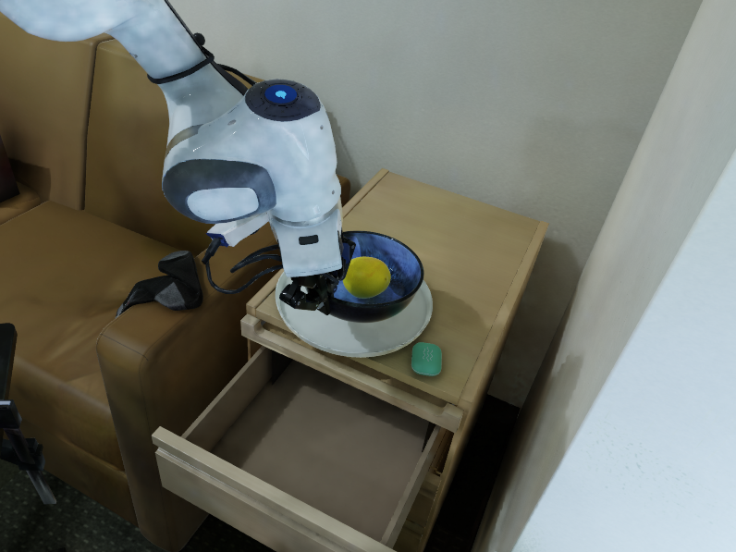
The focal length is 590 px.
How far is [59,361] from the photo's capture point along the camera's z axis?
1.169m

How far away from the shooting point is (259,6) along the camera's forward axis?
1.312m

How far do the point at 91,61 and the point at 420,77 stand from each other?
2.763 ft

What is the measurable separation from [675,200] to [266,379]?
776 millimetres

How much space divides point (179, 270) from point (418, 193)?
53.7cm

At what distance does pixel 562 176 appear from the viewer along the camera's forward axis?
122.6 cm

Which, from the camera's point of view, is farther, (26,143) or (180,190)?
(26,143)

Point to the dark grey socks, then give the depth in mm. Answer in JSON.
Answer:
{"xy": [171, 288], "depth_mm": 1005}

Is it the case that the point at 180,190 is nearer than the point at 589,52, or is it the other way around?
the point at 180,190

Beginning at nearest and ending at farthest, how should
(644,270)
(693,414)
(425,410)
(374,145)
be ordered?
(693,414) → (644,270) → (425,410) → (374,145)

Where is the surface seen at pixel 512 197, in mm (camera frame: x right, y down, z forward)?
(320, -175, 1302)

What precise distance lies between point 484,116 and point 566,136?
171mm

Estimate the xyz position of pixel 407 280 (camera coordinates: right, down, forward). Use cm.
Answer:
(6.1, 0.7, 91.5)

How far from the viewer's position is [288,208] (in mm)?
621

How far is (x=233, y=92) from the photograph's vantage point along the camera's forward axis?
635 mm

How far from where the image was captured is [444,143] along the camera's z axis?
1.302 meters

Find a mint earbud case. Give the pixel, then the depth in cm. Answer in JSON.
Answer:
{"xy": [421, 355], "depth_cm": 89.3}

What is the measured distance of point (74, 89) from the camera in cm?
149.1

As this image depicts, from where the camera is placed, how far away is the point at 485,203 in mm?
1286

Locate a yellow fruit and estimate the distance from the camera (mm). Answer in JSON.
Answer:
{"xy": [376, 278], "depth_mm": 856}
